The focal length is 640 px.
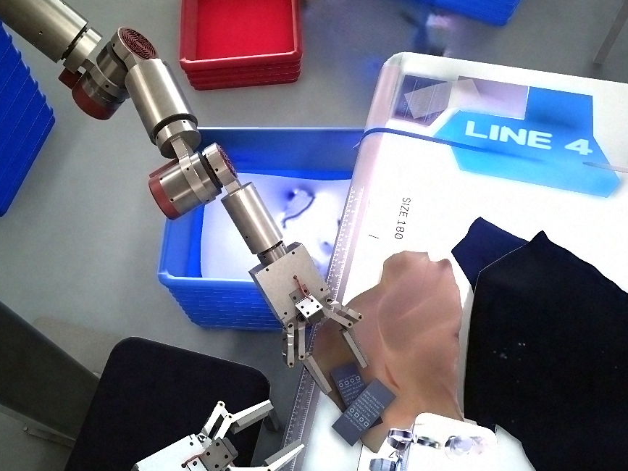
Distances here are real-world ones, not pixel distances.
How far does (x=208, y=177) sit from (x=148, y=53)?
0.253m

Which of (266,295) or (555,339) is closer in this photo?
(266,295)

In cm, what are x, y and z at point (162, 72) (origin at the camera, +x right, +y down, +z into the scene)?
(-21.6, -23.2, 89.7)

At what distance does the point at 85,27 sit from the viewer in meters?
0.934

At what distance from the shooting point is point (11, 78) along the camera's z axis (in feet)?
6.115

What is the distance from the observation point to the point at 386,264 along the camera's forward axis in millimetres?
1049

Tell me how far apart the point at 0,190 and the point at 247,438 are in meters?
1.233

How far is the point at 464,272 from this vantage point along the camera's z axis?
3.479 feet

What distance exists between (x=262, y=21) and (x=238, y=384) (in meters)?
1.492

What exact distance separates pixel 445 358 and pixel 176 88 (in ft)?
1.781

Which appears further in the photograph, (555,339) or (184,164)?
(555,339)

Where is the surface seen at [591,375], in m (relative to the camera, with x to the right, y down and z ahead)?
(0.386, 0.196, 0.939)

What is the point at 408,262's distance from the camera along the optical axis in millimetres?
1027

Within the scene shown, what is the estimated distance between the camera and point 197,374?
1.286 metres

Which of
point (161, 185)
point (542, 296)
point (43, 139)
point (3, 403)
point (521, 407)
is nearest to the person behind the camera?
point (161, 185)

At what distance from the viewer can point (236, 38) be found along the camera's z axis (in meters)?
2.280

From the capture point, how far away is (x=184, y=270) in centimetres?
165.6
